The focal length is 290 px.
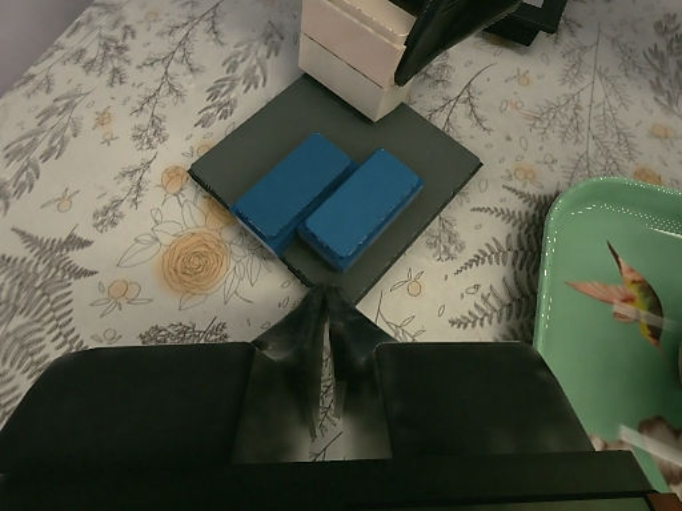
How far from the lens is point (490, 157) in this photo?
19.1 cm

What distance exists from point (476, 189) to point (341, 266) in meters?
0.109

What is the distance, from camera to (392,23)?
0.141 meters

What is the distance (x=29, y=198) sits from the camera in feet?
0.576

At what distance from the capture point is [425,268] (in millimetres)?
169

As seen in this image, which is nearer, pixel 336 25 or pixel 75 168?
pixel 336 25

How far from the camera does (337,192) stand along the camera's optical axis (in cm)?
14.3

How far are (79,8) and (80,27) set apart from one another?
29 millimetres

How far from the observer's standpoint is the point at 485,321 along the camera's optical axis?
0.528 feet

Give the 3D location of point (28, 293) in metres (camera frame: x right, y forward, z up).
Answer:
(-0.174, 0.160, -0.021)

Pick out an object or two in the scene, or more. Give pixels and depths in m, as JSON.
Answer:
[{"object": "blue toy brick", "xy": [273, 217], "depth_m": 0.139}, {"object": "off-white block", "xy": [311, 52], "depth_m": 0.171}]

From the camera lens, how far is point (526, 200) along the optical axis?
18.2 cm

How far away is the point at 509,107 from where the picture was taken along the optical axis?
202 mm

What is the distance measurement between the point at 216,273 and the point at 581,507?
0.168 meters

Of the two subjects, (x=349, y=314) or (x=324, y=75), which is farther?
(x=324, y=75)

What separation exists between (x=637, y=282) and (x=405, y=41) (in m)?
0.184

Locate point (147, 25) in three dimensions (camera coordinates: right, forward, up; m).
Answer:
(-0.146, 0.216, 0.173)

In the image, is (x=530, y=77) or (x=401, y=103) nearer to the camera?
(x=401, y=103)
